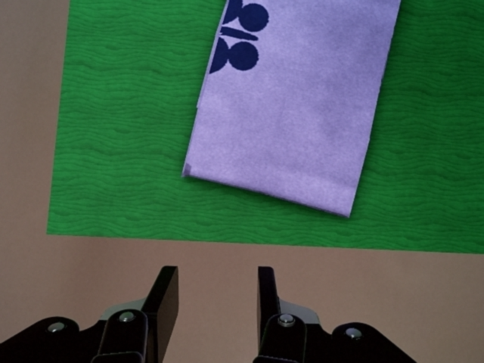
The picture puts point (x=151, y=68) at a depth of thirty-seven centimetres.
The lateral move that lines the hand up with the folded purple cloth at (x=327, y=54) is nine centimetres right.
The forward offset of the folded purple cloth from the gripper's fingertips along the approach axis is twenty-three centimetres.
Measured against the claw, point (x=151, y=68) lies left.
To line up with point (x=277, y=23), the gripper must shift right.
